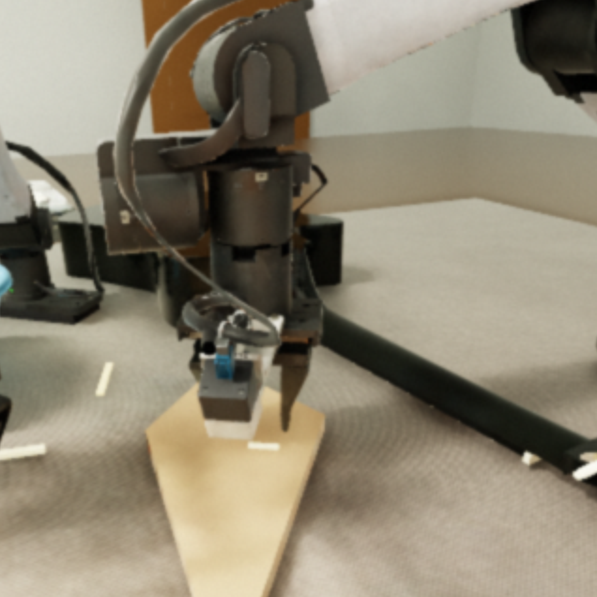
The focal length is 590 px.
Now find how far the spot at pixel <68, 231> is from the spot at pixel <286, 320>. I need it in millimeters. Answer: 624 mm.
Now find how far the spot at pixel <198, 160> is from the spot at pixel <177, 547>. I need it in millimeters. Answer: 249 mm.
Now find how far the spot at pixel <216, 102> is from the spot at pixel <229, 244>. I need it in millimeters. Answer: 88 mm.
Between the spot at pixel <286, 320> and the spot at pixel <198, 160>, which is further from where the shot was taken? Answer: The spot at pixel <286, 320>.
Which object has the greater depth, the spot at pixel <177, 547> or the spot at pixel <68, 231>? Answer: The spot at pixel <68, 231>.
